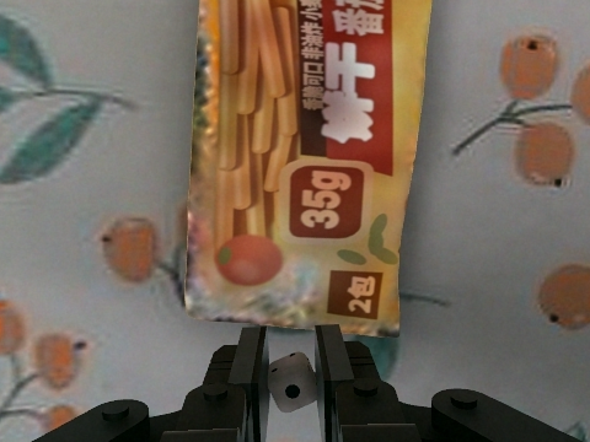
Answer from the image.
1. Is the surface at (589, 402) further away from the camera than the single die at (285, 391)? Reply YES or NO.
YES
2. What's the camera's distance to the surface at (122, 70)? Reply in plain English.
The camera's distance to the surface at (122, 70) comes out to 19.8 cm.
3. Are the camera and the surface at (435, 65) more than 13 cm apart? Reply YES or NO.
YES
4. What's the distance to the surface at (145, 308) from the camera position? Reply in plain English.
In this image, the depth of the surface at (145, 308) is roughly 21.2 cm.
5. Looking at this photo, what's the depth of the surface at (15, 173)? Reply in plain English.
Measured from the camera, the surface at (15, 173) is 20.4 cm away.
